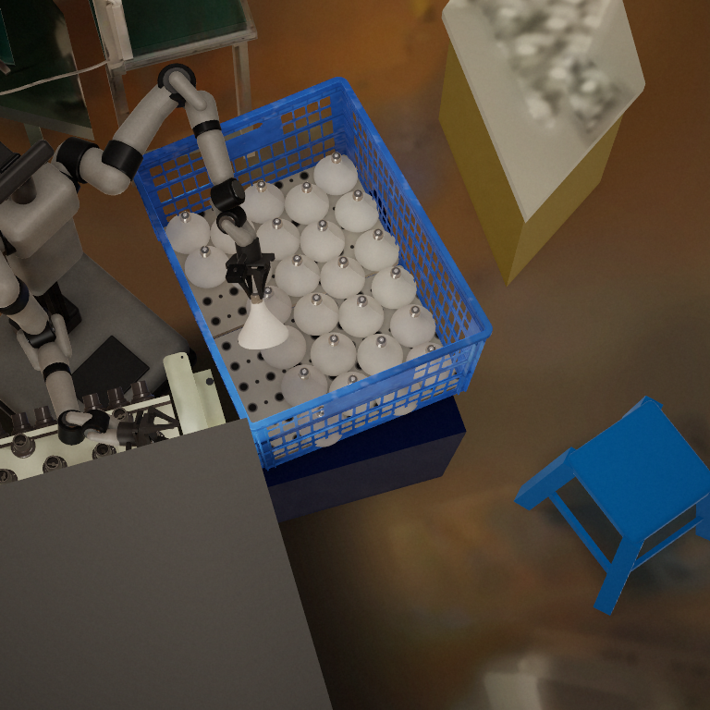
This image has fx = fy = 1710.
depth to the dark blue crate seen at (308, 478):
4.42 m
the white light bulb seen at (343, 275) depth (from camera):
4.49 m
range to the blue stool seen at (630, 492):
4.41 m
